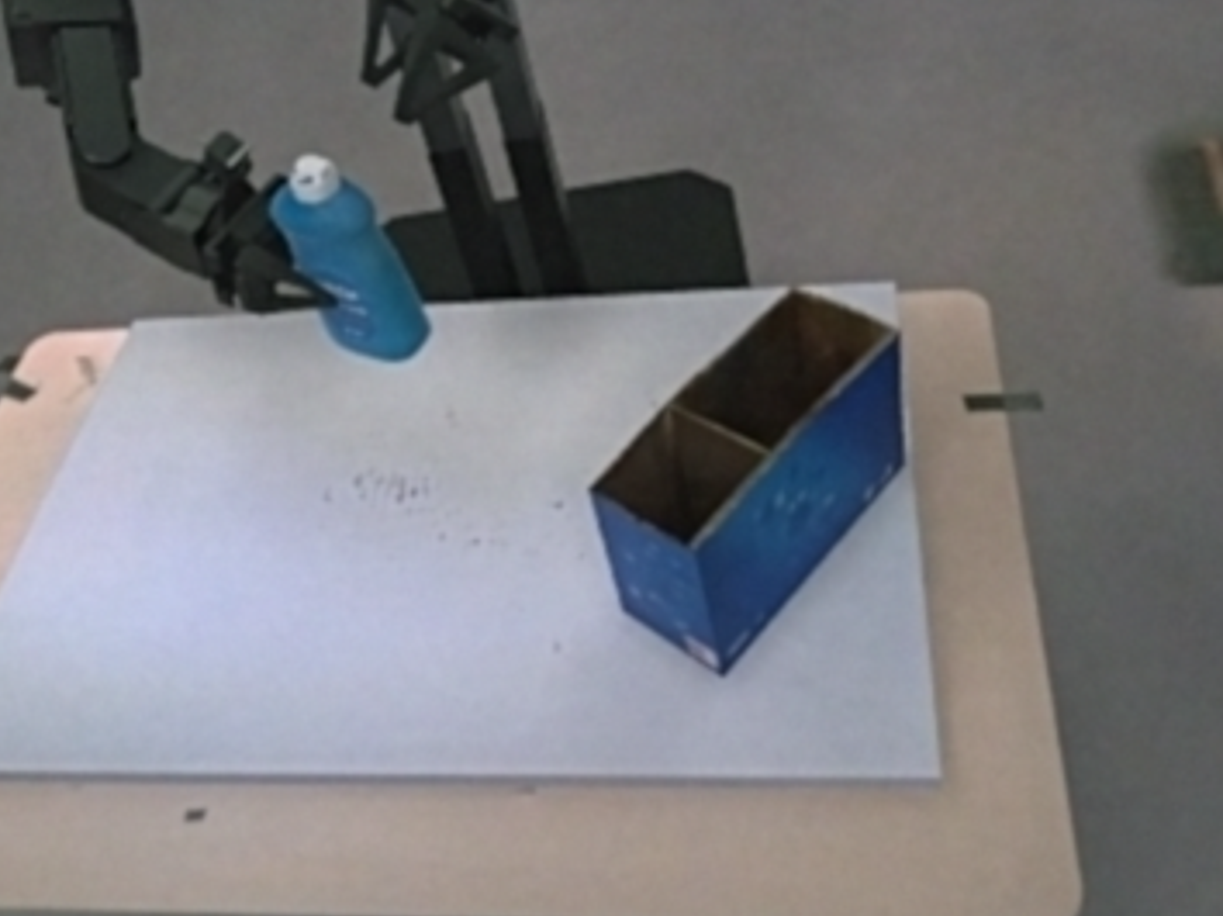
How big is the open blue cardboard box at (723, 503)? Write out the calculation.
Physical span ≈ 29.7 cm
Edges: (628, 615), (880, 321)
Span in the image = √((880 - 628)² + (615 - 321)²) = 387 px
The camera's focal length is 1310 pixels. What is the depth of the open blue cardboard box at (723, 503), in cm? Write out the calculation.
Depth = focal length · physical span / span in the image = 1310 · 29.7 / 387 = 100.5 cm
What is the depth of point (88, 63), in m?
1.096
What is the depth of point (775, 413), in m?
1.097
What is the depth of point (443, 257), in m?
2.015
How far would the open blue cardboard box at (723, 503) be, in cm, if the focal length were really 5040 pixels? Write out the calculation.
Depth = focal length · physical span / span in the image = 5040 · 29.7 / 387 = 386.8 cm
